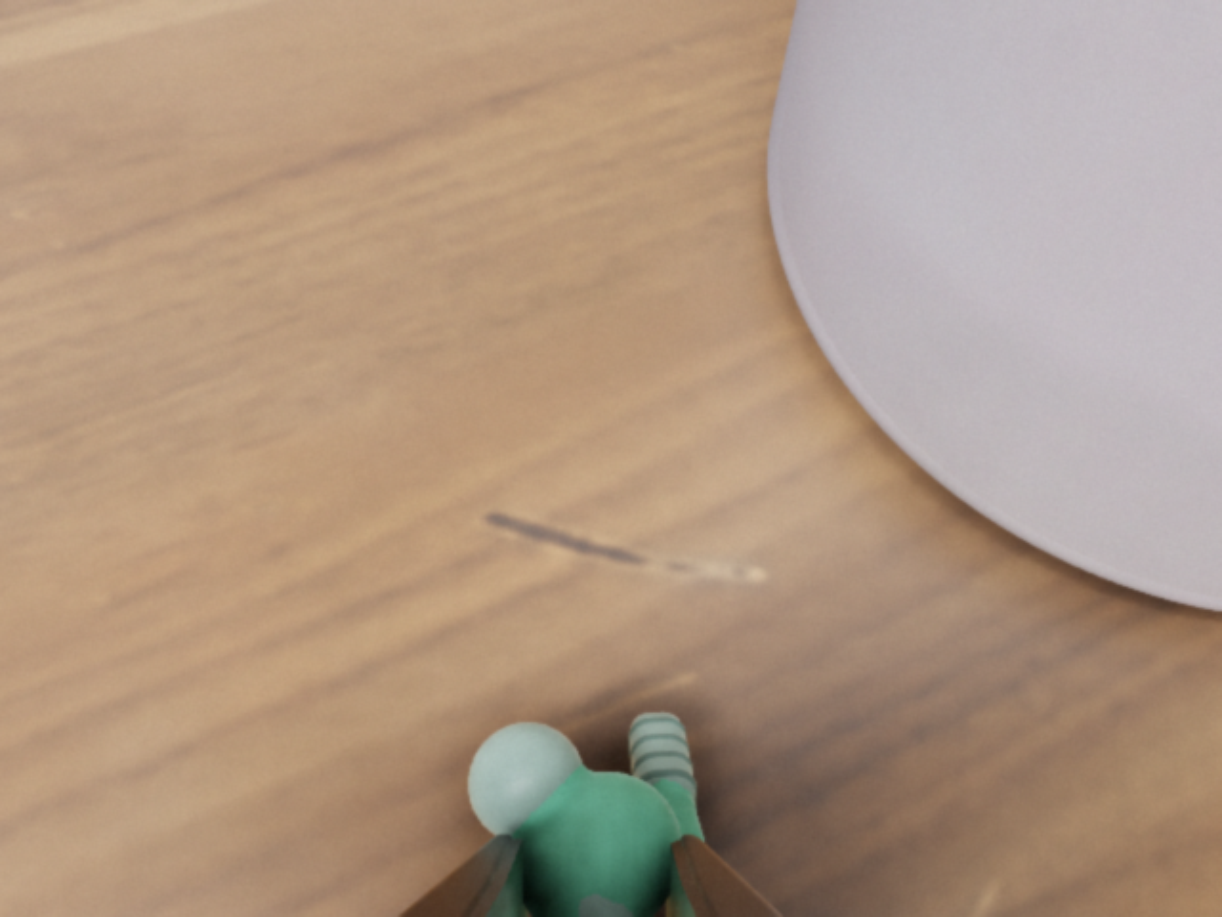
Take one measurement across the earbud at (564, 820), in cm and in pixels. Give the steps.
Real size ~ 2.2 cm
Opposite edges: (485, 827), (696, 811)
Apparent size = sqrt((696 - 485)**2 + (827 - 811)**2) = 212 px
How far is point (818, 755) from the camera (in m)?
0.134
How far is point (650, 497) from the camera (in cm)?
14.9
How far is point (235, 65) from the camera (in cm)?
17.8
